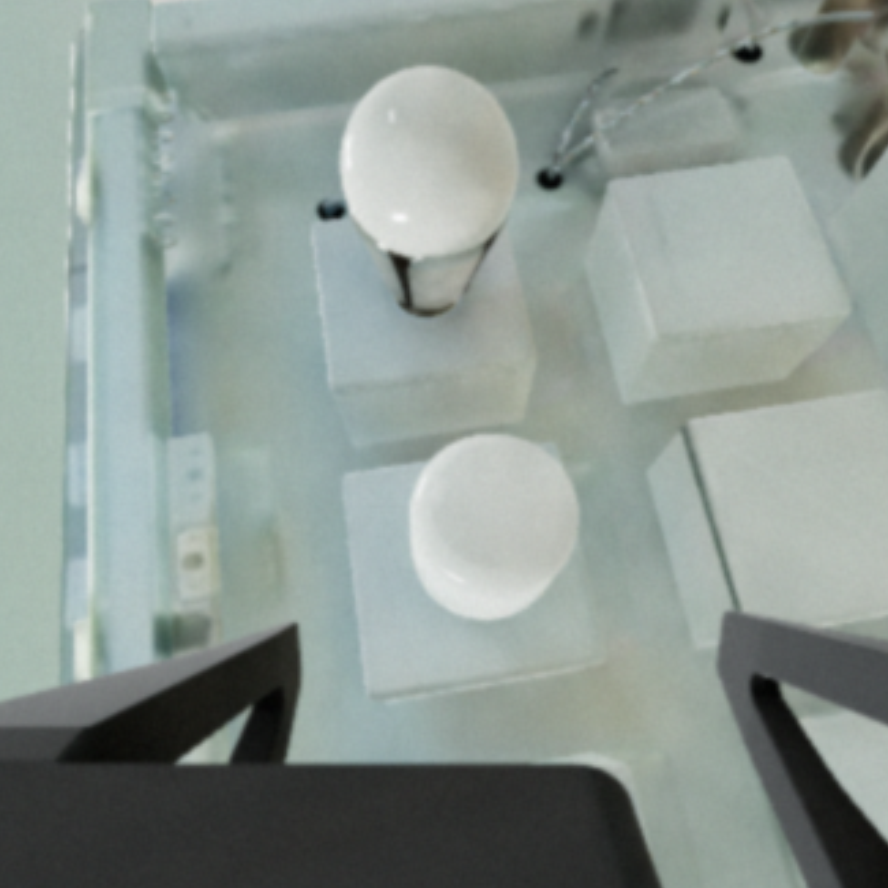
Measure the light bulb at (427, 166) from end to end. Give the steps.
True size ~ 6.5 cm
Edge pixels: (382, 80), (479, 264)
Apparent size = sqrt((479 - 382)**2 + (264 - 80)**2) = 208 px
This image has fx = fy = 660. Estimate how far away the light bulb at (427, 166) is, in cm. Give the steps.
Depth = focal length * true size / apparent size = 660 * 6.5 / 208 = 20.6 cm
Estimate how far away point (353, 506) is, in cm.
25.4
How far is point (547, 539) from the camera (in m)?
0.174
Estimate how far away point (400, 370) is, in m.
0.271
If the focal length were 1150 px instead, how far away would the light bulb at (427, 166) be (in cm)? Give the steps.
Depth = focal length * true size / apparent size = 1150 * 6.5 / 208 = 35.9 cm
